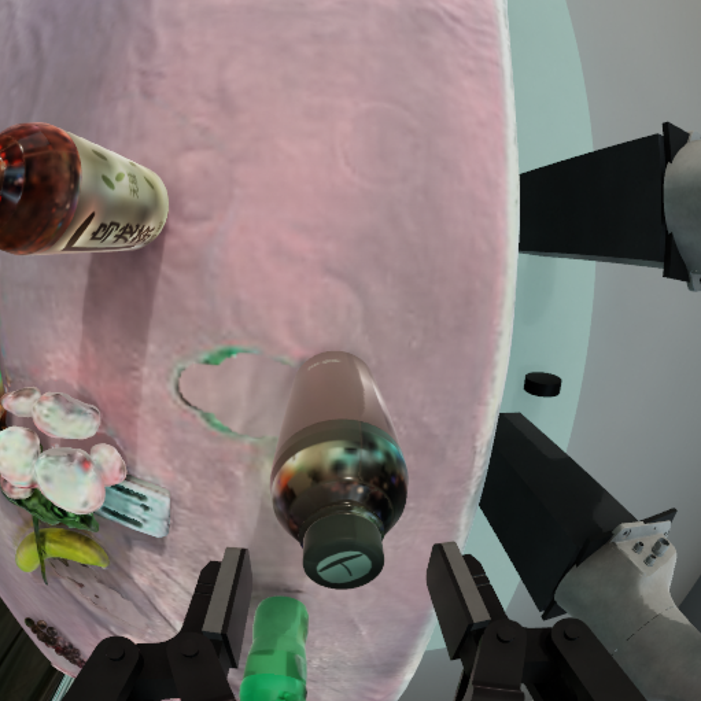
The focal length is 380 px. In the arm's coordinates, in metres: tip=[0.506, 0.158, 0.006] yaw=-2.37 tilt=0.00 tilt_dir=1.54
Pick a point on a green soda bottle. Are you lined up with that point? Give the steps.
Green soda bottle: at (270, 672)
Going straight down, the gripper lands at: (341, 562)
Gap right in the picture ≈ -0.049 m
Gap up in the picture ≈ -0.257 m
Picture right, in the arm's axes = (cos(yaw), sin(yaw)) = (cos(-2.37), sin(-2.37)) = (-0.717, -0.697)
Picture up, in the arm's axes = (-sin(yaw), cos(yaw)) = (0.697, -0.717)
Move = gap right × picture right + gap up × picture up = -0.049 × (-0.717, -0.697) + (-0.257) × (0.697, -0.717) = (-0.144, 0.218) m
Goal = tip + move = (0.506, 0.158) + (-0.144, 0.218) = (0.362, 0.376) m
Length of the move = √((-0.144)² + 0.218²) = 0.261 m
Lined up (within 0.02 m)? 0.261 ≥ 0.02, so no
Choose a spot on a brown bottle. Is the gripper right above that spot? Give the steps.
Brown bottle: at (342, 447)
Going straight down, the gripper lands at: (341, 562)
Gap right in the picture ≈ 0.002 m
Gap up in the picture ≈ 0.026 m
Picture right, in the arm's axes = (cos(yaw), sin(yaw)) = (cos(-2.37), sin(-2.37)) = (-0.717, -0.697)
Picture up, in the arm's axes = (-sin(yaw), cos(yaw)) = (0.697, -0.717)
Move = gap right × picture right + gap up × picture up = 0.002 × (-0.717, -0.697) + 0.026 × (0.697, -0.717) = (0.017, -0.020) m
Goal = tip + move = (0.506, 0.158) + (0.017, -0.020) = (0.523, 0.138) m
Length of the move = √(0.017² + (-0.020)²) = 0.026 m
Lined up (within 0.02 m)? 0.026 ≥ 0.02, so no
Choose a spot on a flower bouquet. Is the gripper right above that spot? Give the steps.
Flower bouquet: at (25, 471)
Going straight down, the gripper lands at: (341, 562)
Gap right in the picture ≈ -0.243 m
Gap up in the picture ≈ -0.061 m (as if seen from straight overhead; perspective puts the point's pixel above the landing spot)
Picture right, in the arm's axes = (cos(yaw), sin(yaw)) = (cos(-2.37), sin(-2.37)) = (-0.717, -0.697)
Picture up, in the arm's axes = (-sin(yaw), cos(yaw)) = (0.697, -0.717)
Move = gap right × picture right + gap up × picture up = -0.243 × (-0.717, -0.697) + (-0.061) × (0.697, -0.717) = (0.132, 0.213) m
Goal = tip + move = (0.506, 0.158) + (0.132, 0.213) = (0.638, 0.371) m
Length of the move = √(0.132² + 0.213²) = 0.251 m
Lined up (within 0.02 m)? 0.251 ≥ 0.02, so no
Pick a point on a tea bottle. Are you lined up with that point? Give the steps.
Tea bottle: at (51, 166)
Going straight down, the gripper lands at: (341, 562)
Gap right in the picture ≈ -0.121 m
Gap up in the picture ≈ 0.143 m
Picture right, in the arm's axes = (cos(yaw), sin(yaw)) = (cos(-2.37), sin(-2.37)) = (-0.717, -0.697)
Picture up, in the arm's axes = (-sin(yaw), cos(yaw)) = (0.697, -0.717)
Move = gap right × picture right + gap up × picture up = -0.121 × (-0.717, -0.697) + 0.143 × (0.697, -0.717) = (0.186, -0.018) m
Goal = tip + move = (0.506, 0.158) + (0.186, -0.018) = (0.692, 0.140) m
Length of the move = √(0.186² + (-0.018)²) = 0.187 m
Lined up (within 0.02 m)? 0.187 ≥ 0.02, so no
